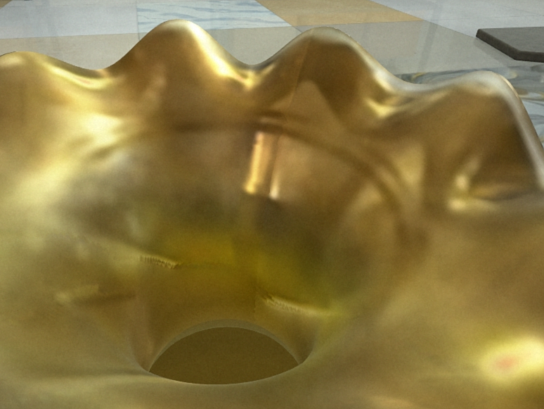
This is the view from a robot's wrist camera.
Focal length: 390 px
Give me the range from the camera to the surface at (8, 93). 7.7cm
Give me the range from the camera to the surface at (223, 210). 10.5cm
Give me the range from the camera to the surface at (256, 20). 159.8cm
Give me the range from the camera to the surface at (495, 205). 6.6cm
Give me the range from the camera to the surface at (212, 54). 10.6cm
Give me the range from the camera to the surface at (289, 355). 19.4cm
